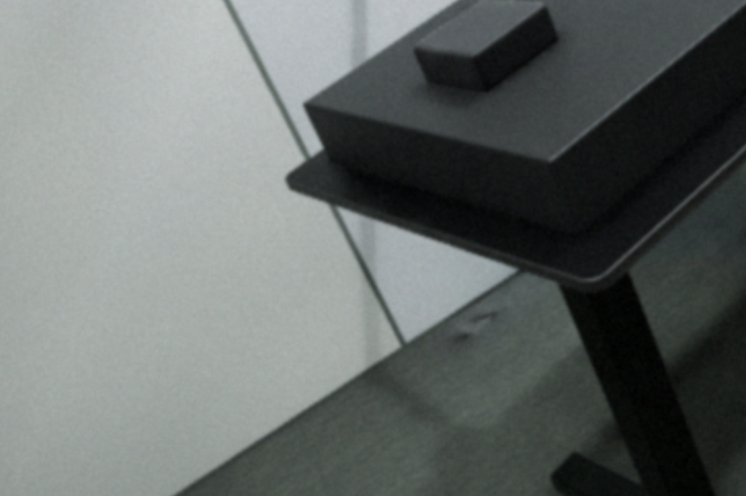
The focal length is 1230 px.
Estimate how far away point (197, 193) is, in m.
2.293
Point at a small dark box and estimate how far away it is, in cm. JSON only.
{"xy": [494, 46], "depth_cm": 133.9}
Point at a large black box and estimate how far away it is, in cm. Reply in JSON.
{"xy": [556, 138], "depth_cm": 118.8}
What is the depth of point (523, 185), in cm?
121.4
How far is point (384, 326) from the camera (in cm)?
253.8
